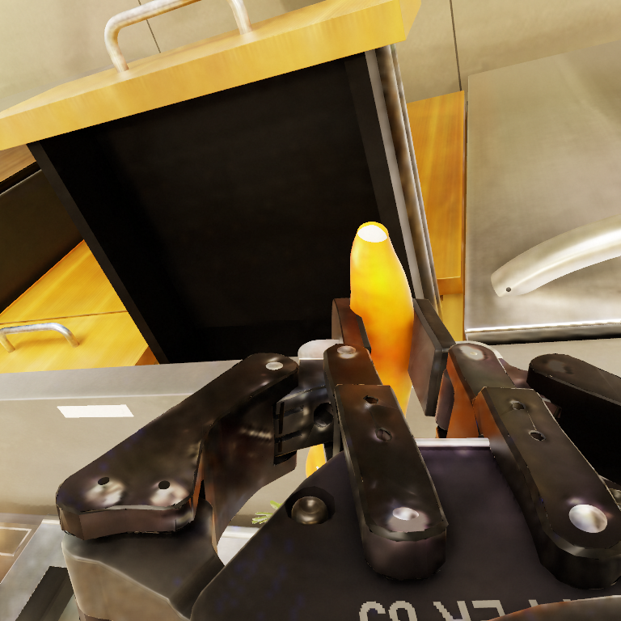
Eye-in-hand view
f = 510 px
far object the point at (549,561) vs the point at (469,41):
The point at (469,41).
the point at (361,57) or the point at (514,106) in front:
The point at (361,57).
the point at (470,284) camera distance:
39cm.
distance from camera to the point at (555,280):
36cm.
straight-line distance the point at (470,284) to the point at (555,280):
6cm.
